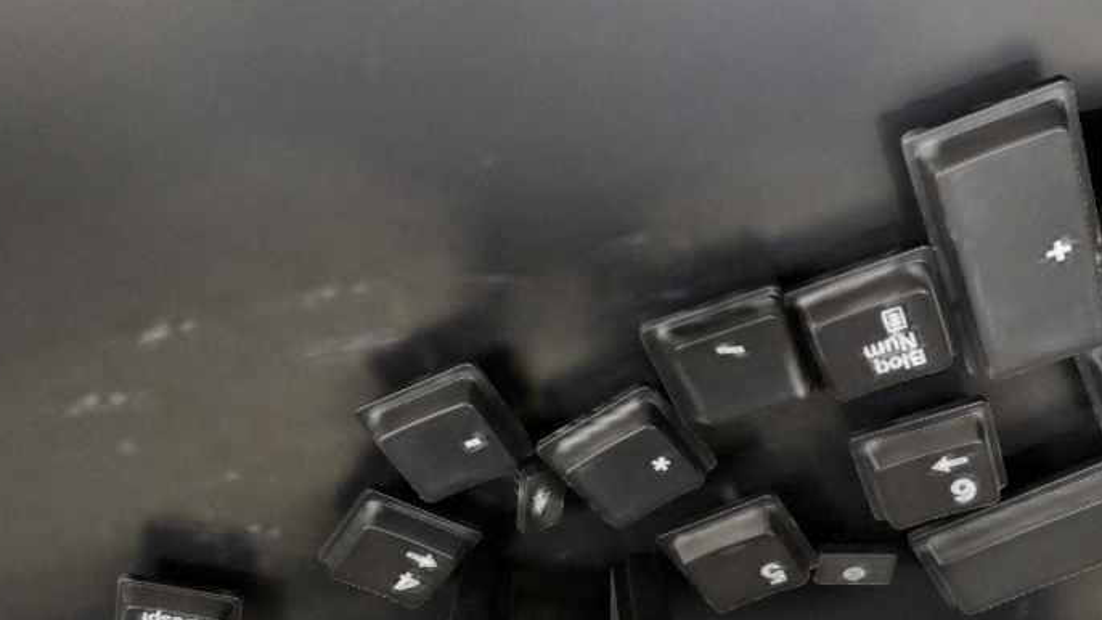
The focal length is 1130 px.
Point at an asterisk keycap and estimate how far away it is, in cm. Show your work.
Location: (598, 447)
Endpoints: (574, 489), (683, 425)
Span in pixels = √((683 − 574)² + (489 − 425)²) = 126 px
Actual span ≈ 1.7 cm
Depth = focal length × actual span / span in pixels = 1130 × 1.7 / 126 = 15.2 cm
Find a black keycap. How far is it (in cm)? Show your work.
Location: (750, 341)
Endpoints: (663, 382), (796, 336)
Span in pixels = √((796 − 663)² + (382 − 336)²) = 141 px
Actual span ≈ 1.7 cm
Depth = focal length × actual span / span in pixels = 1130 × 1.7 / 141 = 13.6 cm
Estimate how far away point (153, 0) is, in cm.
11.9
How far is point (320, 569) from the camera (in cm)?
17.2
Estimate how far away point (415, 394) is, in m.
0.143
